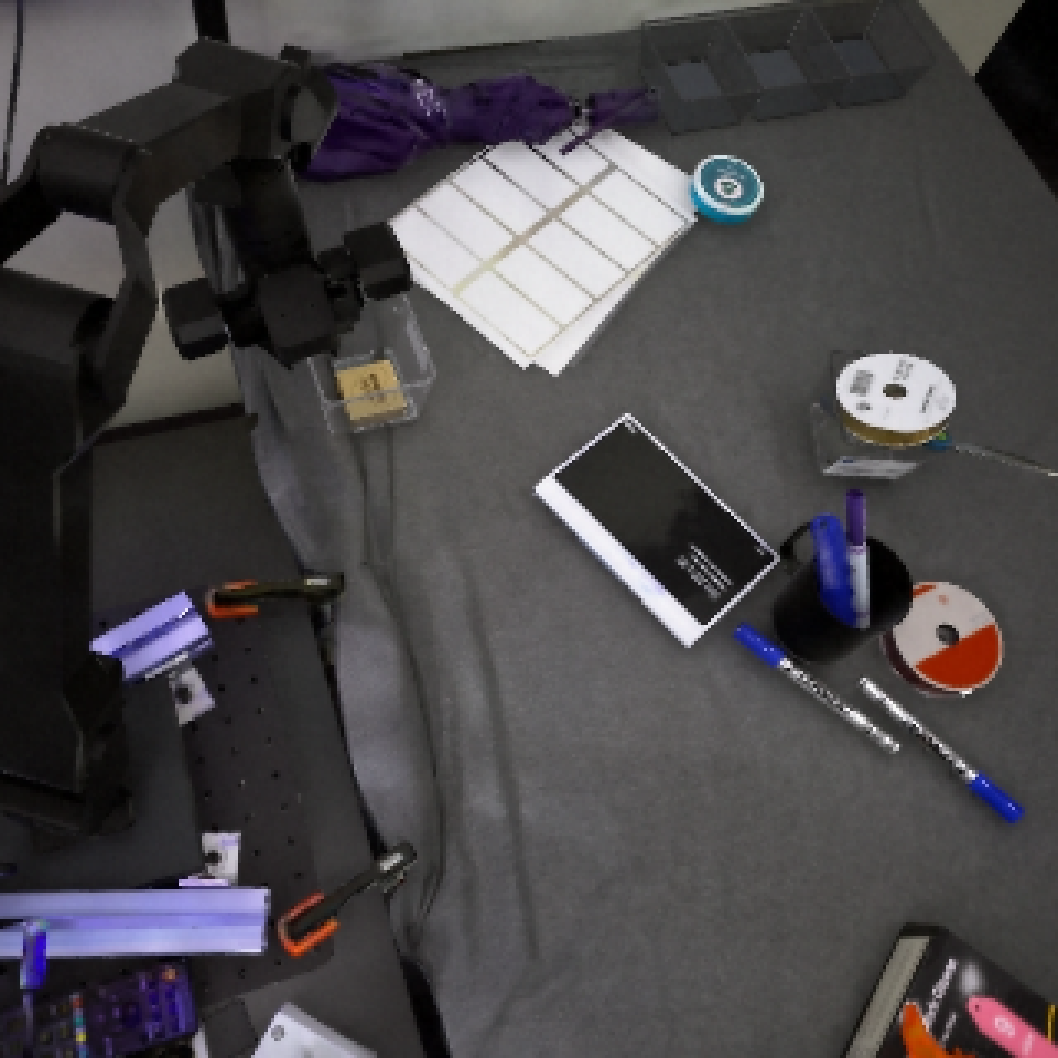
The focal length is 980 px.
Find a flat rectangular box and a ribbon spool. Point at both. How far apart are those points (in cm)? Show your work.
Flat rectangular box: at (676, 580), depth ~ 84.5 cm
Ribbon spool: at (924, 401), depth ~ 85.4 cm
Difference in the image plane ~ 26.7 cm
Depth difference = 85.4 - 84.5 = 0.9 cm
Total distance = sqrt(difference in the image plane**2 + depth difference**2) = sqrt(26.7**2 + 0.9**2) = 26.7 cm
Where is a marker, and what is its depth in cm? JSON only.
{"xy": [894, 712], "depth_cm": 82.5}
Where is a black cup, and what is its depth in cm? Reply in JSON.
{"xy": [821, 646], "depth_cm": 79.6}
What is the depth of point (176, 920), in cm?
66.4
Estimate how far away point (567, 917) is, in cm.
73.6
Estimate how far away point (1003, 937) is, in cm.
76.8
